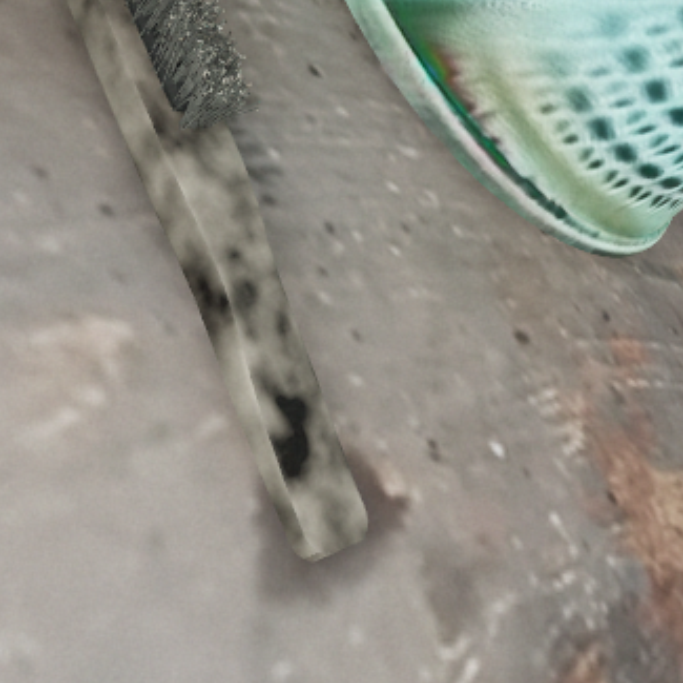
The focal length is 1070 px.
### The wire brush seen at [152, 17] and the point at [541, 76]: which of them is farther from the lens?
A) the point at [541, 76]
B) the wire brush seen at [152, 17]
A

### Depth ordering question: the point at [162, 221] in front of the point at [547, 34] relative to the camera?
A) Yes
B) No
A

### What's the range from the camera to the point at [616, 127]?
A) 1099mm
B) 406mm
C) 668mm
B

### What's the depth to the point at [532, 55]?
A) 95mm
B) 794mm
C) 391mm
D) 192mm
C

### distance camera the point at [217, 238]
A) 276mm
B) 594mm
A

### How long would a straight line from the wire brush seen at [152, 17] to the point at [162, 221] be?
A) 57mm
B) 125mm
A

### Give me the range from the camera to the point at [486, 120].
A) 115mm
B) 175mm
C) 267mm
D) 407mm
D

